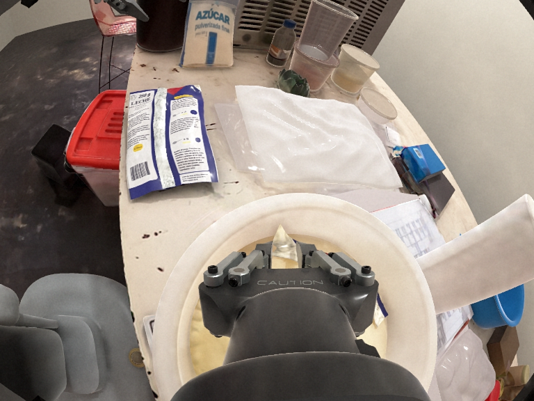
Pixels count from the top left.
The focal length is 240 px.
Does the end effector need a leftward or rightward shift to align with the white plastic bag near 320,140? Answer: Right
Would lining up on the clear plastic cup near 322,20 mean heading right? Return a boolean. Answer: True
how far forward must the claw go to be level with the white plastic bag near 320,140 Answer: ~0.185 m
Along the line the hand is pointing, how far ahead of the fingertips does the clear plastic cup near 322,20 lie? Answer: ~0.194 m
